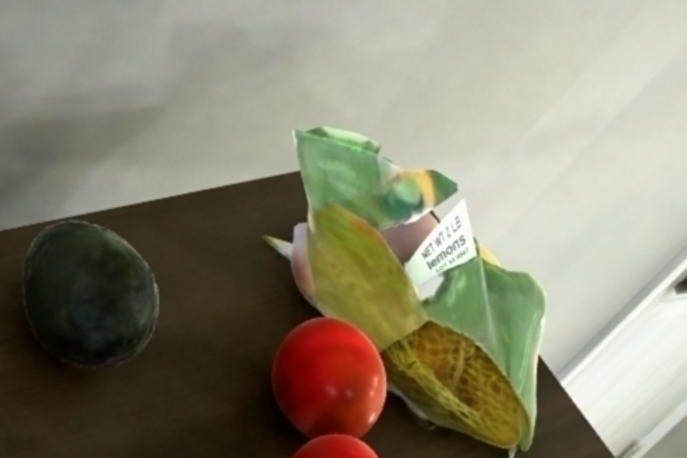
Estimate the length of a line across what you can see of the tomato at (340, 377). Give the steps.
Real size ~ 6.1 cm
Edges: (272, 379), (385, 376)
Size in pixels = sqrt((385 - 272)**2 + (379 - 376)**2) = 113 px
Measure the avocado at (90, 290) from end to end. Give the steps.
Real size ~ 7.1 cm
Edges: (90, 224), (90, 368)
Size in pixels = 368 - 224 = 144 px
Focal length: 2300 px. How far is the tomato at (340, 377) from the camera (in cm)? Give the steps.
Depth = focal length * real size / size in pixels = 2300 * 6.1 / 113 = 124.2 cm
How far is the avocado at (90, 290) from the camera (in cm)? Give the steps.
Depth = focal length * real size / size in pixels = 2300 * 7.1 / 144 = 113.4 cm
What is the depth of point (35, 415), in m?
1.123
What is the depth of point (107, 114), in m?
1.427
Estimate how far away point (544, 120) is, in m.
1.964
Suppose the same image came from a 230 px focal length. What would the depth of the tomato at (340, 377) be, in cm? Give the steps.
Depth = focal length * real size / size in pixels = 230 * 6.1 / 113 = 12.4 cm
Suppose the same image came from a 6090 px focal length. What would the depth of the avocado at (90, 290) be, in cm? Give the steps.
Depth = focal length * real size / size in pixels = 6090 * 7.1 / 144 = 300.3 cm
